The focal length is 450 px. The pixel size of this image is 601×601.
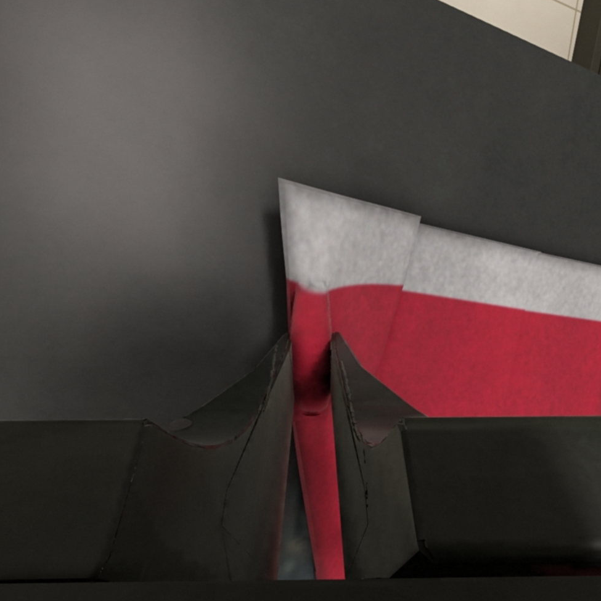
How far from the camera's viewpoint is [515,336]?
205 millimetres

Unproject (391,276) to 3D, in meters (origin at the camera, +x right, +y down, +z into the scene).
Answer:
(0.035, -0.009, 0.173)

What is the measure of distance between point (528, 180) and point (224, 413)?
0.185 meters

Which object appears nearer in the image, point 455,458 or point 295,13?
point 455,458

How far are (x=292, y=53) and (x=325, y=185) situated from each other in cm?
4.6

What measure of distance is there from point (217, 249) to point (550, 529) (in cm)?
14.8

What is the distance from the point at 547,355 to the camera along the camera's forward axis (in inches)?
8.36

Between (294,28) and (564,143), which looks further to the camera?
(564,143)

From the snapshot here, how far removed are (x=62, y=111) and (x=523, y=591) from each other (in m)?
0.166

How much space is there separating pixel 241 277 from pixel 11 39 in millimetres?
94

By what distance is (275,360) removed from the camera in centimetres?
11.6

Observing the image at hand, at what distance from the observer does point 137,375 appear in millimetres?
160

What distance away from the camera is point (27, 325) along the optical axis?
149 mm

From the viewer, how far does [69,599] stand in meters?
0.028

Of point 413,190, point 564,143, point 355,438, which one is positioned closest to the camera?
point 355,438

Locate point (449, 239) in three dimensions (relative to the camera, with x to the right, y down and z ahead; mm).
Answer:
(62, -25, 186)

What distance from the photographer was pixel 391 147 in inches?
7.14

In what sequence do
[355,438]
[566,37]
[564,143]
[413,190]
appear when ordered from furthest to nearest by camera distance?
[566,37]
[564,143]
[413,190]
[355,438]

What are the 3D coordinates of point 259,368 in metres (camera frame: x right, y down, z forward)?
(-0.010, 0.017, 0.110)

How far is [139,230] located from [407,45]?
0.123 m

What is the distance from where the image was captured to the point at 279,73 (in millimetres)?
165

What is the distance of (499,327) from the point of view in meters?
0.201

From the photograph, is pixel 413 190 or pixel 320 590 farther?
pixel 413 190
